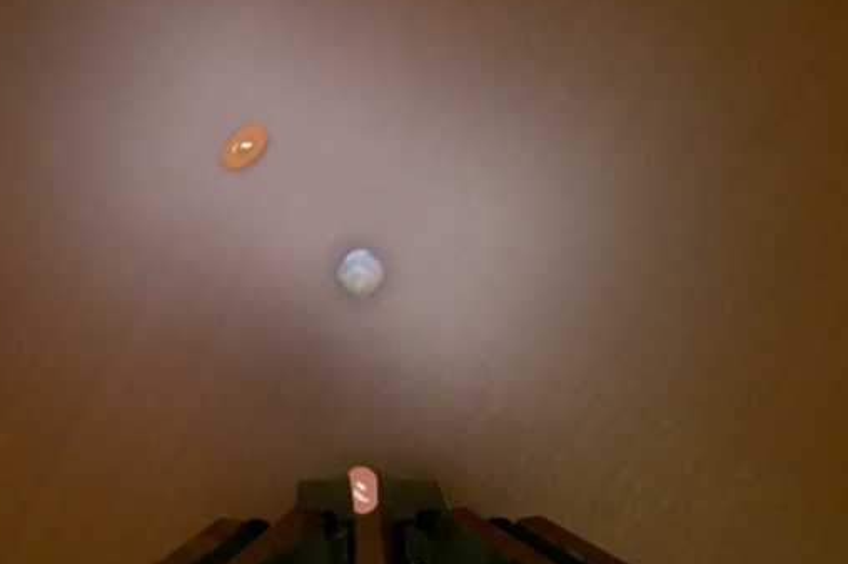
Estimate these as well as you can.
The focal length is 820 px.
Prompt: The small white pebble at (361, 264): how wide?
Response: Something like 15 mm.

